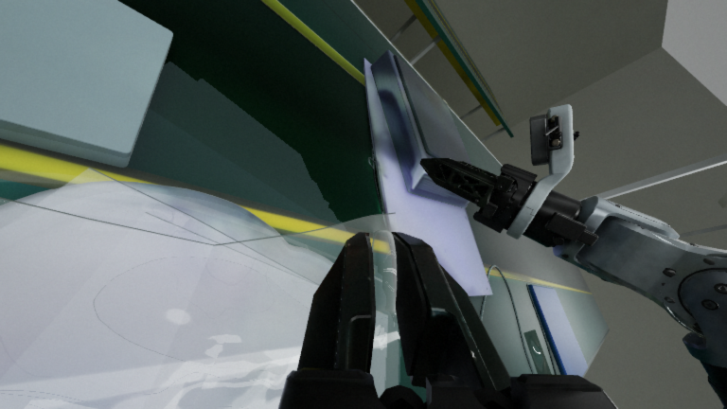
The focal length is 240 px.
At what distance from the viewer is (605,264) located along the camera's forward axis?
7.38 inches

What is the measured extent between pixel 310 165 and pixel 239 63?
144 mm

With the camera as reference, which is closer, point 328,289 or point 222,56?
point 328,289

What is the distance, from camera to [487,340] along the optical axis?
0.06m

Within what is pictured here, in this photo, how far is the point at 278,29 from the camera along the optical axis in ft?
1.23

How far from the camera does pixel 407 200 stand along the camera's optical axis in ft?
1.44

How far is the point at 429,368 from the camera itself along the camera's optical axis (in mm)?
62

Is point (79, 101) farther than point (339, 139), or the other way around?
point (339, 139)

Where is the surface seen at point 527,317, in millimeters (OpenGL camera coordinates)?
(463, -319, -687)

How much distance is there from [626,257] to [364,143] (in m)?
0.34

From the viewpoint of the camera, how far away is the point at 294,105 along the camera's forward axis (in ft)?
1.09

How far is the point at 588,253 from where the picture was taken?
0.20 m

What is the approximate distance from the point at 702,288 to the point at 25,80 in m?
0.42

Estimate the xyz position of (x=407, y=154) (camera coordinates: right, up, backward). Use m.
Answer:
(0.082, 0.092, -0.451)

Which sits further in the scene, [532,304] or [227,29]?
[532,304]

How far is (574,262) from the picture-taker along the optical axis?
20.6cm

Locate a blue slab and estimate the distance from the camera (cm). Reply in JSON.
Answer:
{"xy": [555, 317], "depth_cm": 85.4}

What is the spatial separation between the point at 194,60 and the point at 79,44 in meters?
0.10
